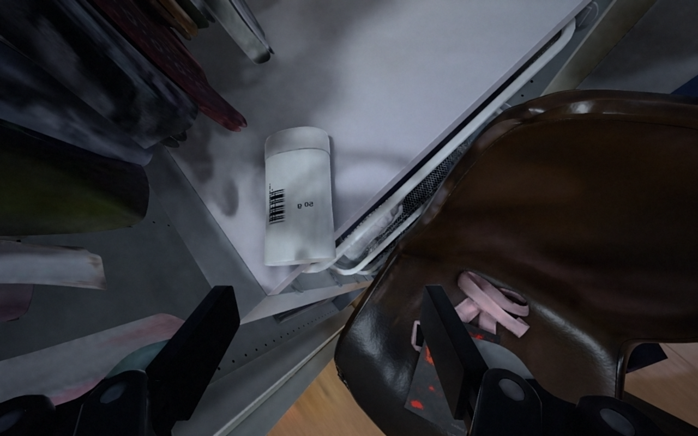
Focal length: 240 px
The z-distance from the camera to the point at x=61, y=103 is 5 in.
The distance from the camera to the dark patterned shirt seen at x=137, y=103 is 4 in.
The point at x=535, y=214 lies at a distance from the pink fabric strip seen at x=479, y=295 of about 10 in.
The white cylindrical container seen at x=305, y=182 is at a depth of 7 in.
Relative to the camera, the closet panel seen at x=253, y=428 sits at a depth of 14 in.
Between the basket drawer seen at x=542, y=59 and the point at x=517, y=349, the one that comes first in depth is the basket drawer seen at x=542, y=59.
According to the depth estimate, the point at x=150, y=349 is 3 in from the camera.
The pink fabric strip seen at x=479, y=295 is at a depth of 21 in.
